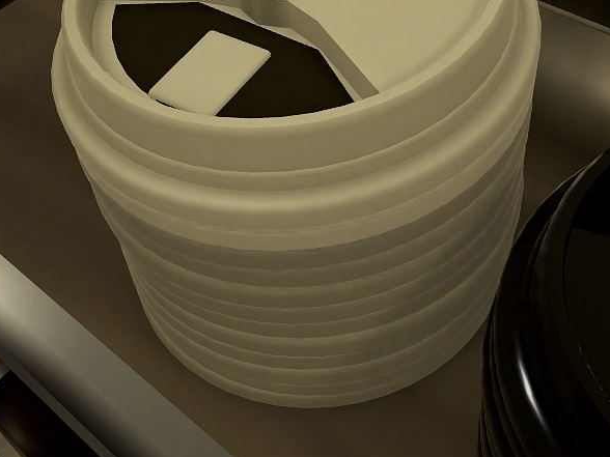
How far is point [314, 269] from where the picture was taken?
a) 44.1 cm
b) 9.2 cm
c) 26.2 cm
d) 15.5 cm
d
From this vantage point, how far off is the white lid at pixel [407, 49]?
a) 10.0 cm
b) 14.4 cm
c) 6.9 cm
b
What depth does the camera see point [222, 346] at?
a) 18.3 cm
b) 31.5 cm
a
between point [551, 347] and point [373, 379] which is further from camera
a) point [373, 379]
b) point [551, 347]
a
Camera-to-point [96, 138] range?
a) 15.3 cm
b) 31.1 cm
c) 63.3 cm
d) 128.8 cm
a
What's the depth to point [155, 281]?
a) 33.4 cm
b) 17.7 cm
b
